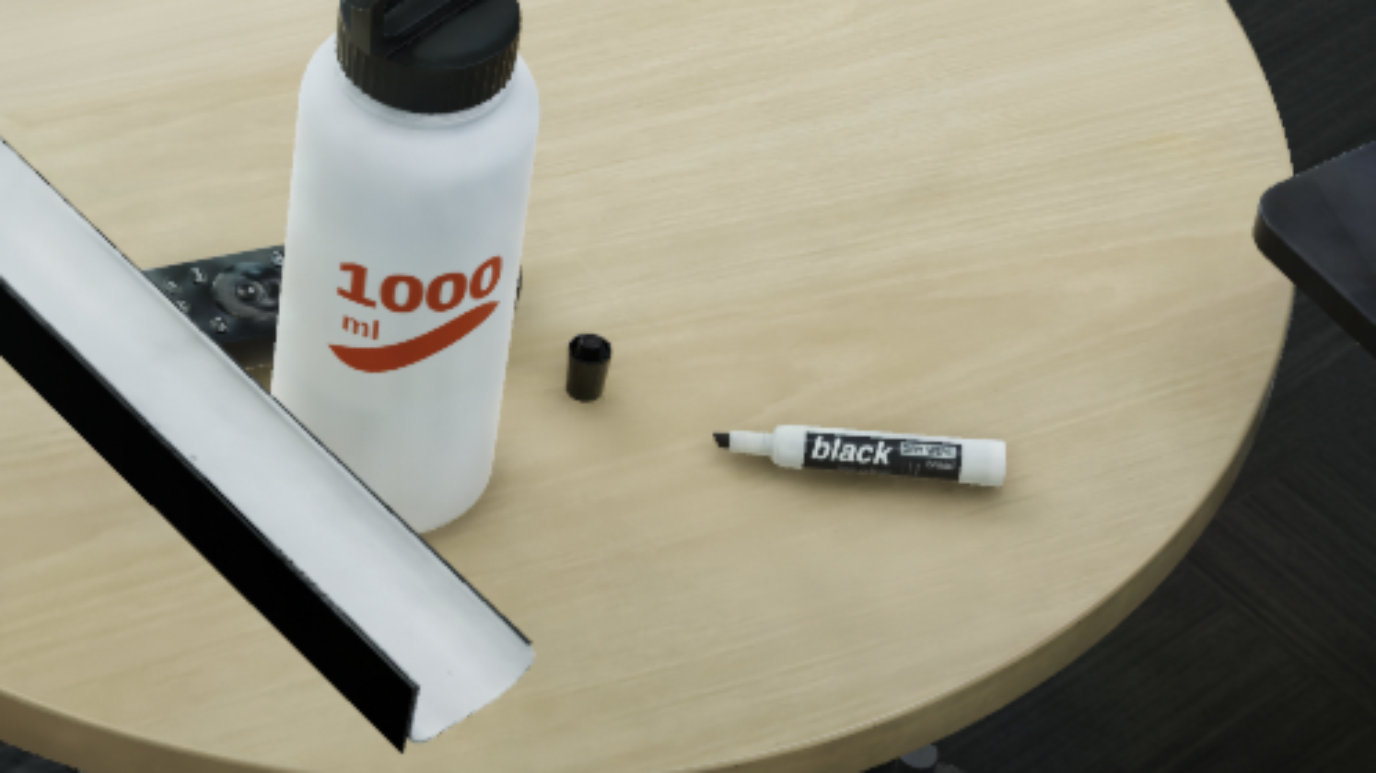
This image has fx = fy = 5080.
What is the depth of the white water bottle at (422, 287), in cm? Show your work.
Physical span ≈ 9.0 cm
Endpoints: (282, 273), (516, 297)
Span in the image = √((516 - 282)² + (297 - 273)²) = 235 px
Distance from the camera = focal length × physical span / span in the image = 5080 × 9.0 / 235 = 194.6 cm
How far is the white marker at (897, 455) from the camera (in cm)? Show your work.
Physical span ≈ 11.6 cm
Endpoints: (716, 442), (1005, 463)
Span in the image = √((1005 - 716)² + (463 - 442)²) = 290 px
Distance from the camera = focal length × physical span / span in the image = 5080 × 11.6 / 290 = 203.2 cm
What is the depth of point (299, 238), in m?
1.924
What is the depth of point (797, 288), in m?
2.125
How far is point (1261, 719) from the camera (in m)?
2.869
